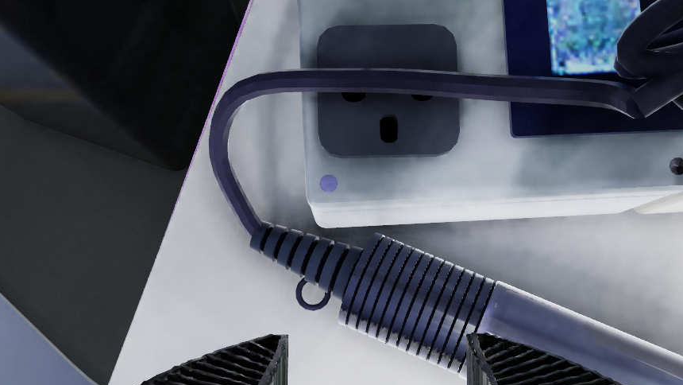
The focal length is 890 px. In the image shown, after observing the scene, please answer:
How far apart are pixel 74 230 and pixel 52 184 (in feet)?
0.145

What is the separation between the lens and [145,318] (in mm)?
313

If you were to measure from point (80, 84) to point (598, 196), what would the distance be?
323 mm

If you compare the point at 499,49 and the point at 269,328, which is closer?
the point at 499,49

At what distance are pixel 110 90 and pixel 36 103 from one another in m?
0.130

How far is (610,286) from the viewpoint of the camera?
31.4cm

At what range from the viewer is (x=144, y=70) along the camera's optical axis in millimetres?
564

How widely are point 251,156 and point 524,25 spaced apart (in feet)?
0.376

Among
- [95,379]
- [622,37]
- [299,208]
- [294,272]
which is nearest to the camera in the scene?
[622,37]

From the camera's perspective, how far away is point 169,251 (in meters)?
0.316

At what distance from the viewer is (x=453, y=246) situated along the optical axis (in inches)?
12.44

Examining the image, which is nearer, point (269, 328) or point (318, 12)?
point (318, 12)

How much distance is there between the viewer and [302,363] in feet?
1.019

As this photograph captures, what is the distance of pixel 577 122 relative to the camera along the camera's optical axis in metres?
0.246

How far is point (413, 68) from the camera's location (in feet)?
0.811

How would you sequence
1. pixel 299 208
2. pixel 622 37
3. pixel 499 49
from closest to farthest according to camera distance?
pixel 622 37 < pixel 499 49 < pixel 299 208

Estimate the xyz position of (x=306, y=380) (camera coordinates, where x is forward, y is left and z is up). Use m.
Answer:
(0.310, 0.012, -0.065)

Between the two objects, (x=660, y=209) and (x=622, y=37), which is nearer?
(x=622, y=37)

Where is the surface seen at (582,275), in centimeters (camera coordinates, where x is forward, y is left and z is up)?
(31.4, -8.6, -3.0)

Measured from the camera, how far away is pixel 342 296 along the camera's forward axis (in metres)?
0.292

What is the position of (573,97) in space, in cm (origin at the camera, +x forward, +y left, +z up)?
(21.0, -5.5, 2.3)

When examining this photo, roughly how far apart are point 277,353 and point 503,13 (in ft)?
0.408

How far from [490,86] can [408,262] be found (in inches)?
3.33
